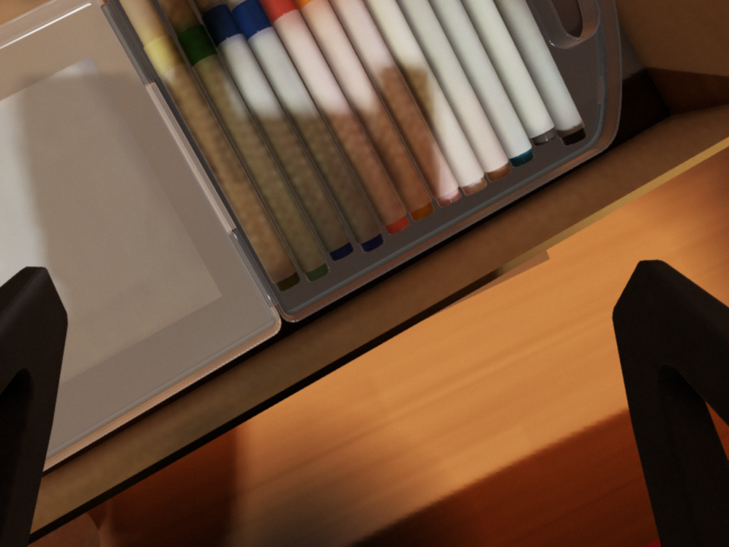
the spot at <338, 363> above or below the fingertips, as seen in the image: Below.
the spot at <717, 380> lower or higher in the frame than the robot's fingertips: Lower.
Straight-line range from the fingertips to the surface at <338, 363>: 3.6 inches.
